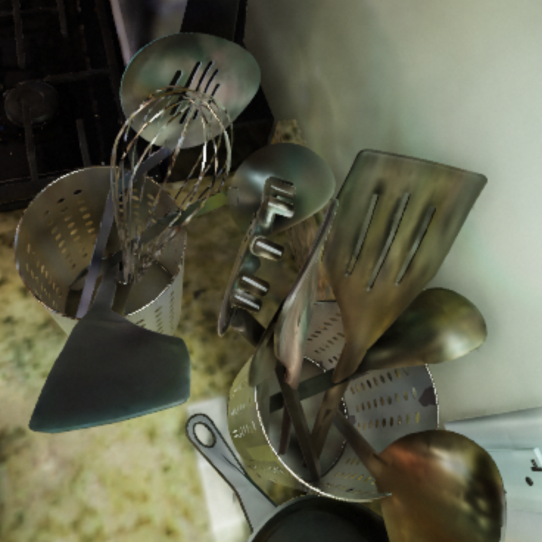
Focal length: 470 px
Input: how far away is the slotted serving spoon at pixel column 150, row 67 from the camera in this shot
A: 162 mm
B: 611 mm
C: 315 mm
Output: C
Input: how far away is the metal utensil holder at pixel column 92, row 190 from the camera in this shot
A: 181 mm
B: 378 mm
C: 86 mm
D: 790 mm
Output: B
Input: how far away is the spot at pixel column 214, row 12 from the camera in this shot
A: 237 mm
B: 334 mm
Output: B
